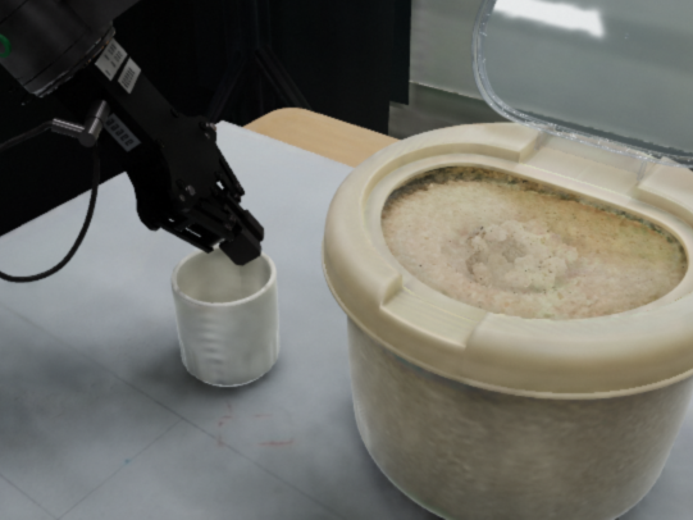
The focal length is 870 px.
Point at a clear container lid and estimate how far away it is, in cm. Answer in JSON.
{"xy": [605, 100], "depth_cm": 45.0}
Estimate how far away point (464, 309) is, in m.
0.365
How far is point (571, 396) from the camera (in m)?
0.342
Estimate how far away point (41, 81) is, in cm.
43.2
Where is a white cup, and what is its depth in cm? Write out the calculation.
Pixel: (240, 306)
Edges: (175, 319), (277, 311)
Size in the image = √((277 - 175)² + (319 - 311)²) = 102 px
True size ≈ 6.1 cm
Distance = focal length · true size / size in the image = 870 · 6.1 / 102 = 52.0 cm
